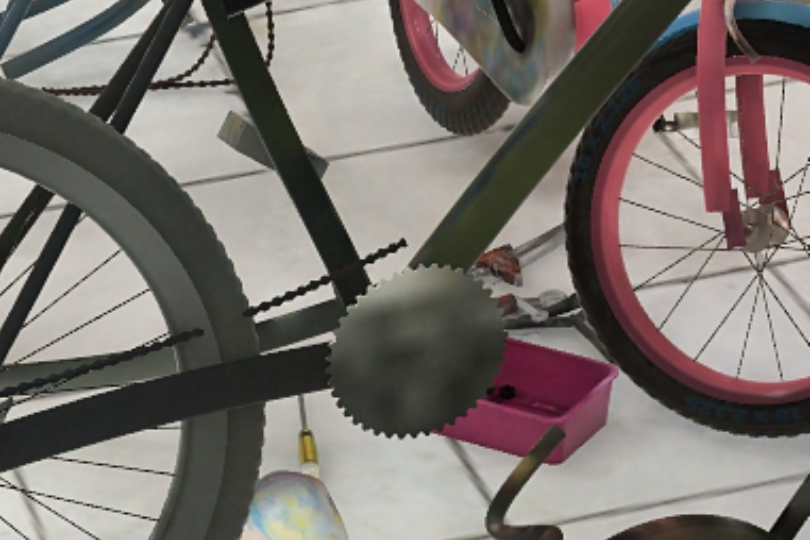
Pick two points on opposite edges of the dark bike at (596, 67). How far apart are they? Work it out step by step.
Physical span ~ 4.9 cm
Opposite edges: (577, 51), (618, 85)
Apparent span = sqrt((618 - 577)**2 + (85 - 51)**2) = 53 px
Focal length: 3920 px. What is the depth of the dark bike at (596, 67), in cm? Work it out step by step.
Depth = focal length * physical span / apparent span = 3920 * 4.9 / 53 = 362.4 cm
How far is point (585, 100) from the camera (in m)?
3.55
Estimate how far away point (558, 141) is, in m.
3.56
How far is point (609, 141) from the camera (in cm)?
409.1
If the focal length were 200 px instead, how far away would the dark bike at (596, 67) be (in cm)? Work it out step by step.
Depth = focal length * physical span / apparent span = 200 * 4.9 / 53 = 18.5 cm
